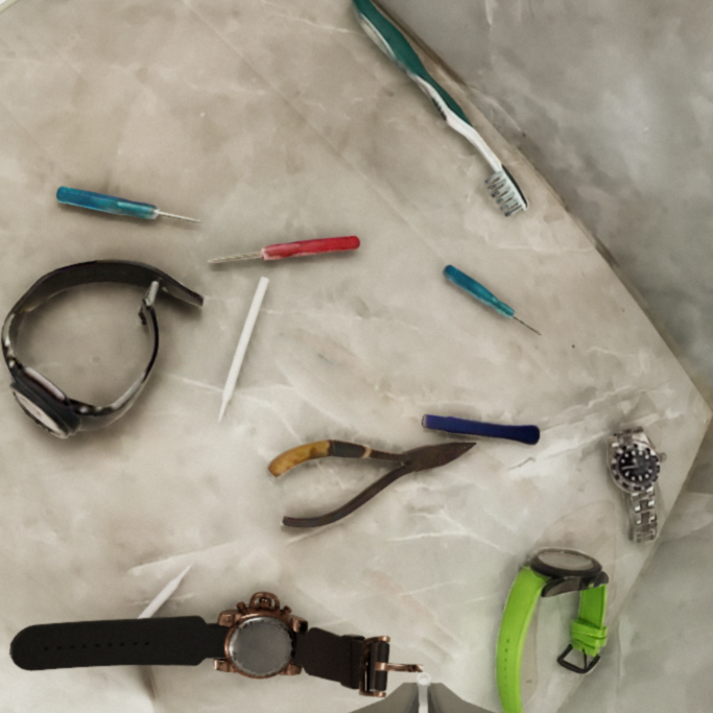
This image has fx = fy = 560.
<question>From where the camera stands, is point (62, 462) or the red mini screwdriver near (309, 245) closer? Reply in plain English.</question>
<answer>Of the two, point (62, 462) and the red mini screwdriver near (309, 245), the one nearest the camera is point (62, 462).</answer>
<question>Tell me which of the blue mini screwdriver near (87, 200) and the bracelet watch near (628, 450) sits nearer to the lens. Reply in plain English.</question>
<answer>Of the bracelet watch near (628, 450) and the blue mini screwdriver near (87, 200), the one nearer the lens is the blue mini screwdriver.</answer>
<question>Can you tell how far point (101, 696) is from the camera (centimeters)? Reply in plain English.</question>
<answer>Seen from the camera, point (101, 696) lies at a depth of 23.2 cm.</answer>
<question>Which one is deeper in the image, the black watch near (36, 389) or point (291, 670)? Reply in plain English.</question>
<answer>When point (291, 670) and the black watch near (36, 389) are compared by camera distance, the farther is point (291, 670).</answer>
<question>Which is farther away in this picture, point (458, 703) or point (680, 366)? Reply in plain English.</question>
<answer>Of point (458, 703) and point (680, 366), the camera is farther from point (680, 366).</answer>
<question>Give the depth of point (491, 379) relative to the camera. Report lengths in centimeters. Reply in plain English.</question>
<answer>Point (491, 379) appears at a camera distance of 33.1 cm.</answer>
<question>Work out how far point (198, 31) is from the camera's viewpoint. Report lengths in centimeters. Reply in plain English.</question>
<answer>Point (198, 31) lies at roughly 28.0 cm from the camera.</answer>
